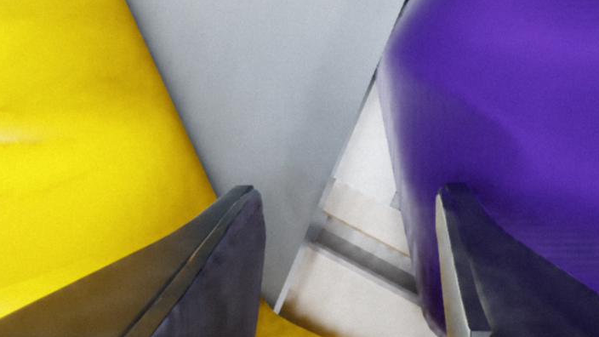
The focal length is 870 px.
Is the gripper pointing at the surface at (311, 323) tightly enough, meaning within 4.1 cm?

yes

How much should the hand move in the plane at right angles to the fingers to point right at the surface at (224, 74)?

left by 2.9 cm, up by 3.2 cm

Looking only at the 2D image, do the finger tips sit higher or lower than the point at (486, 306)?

higher

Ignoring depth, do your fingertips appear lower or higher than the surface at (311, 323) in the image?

higher

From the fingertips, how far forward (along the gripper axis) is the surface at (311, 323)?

approx. 2.8 cm

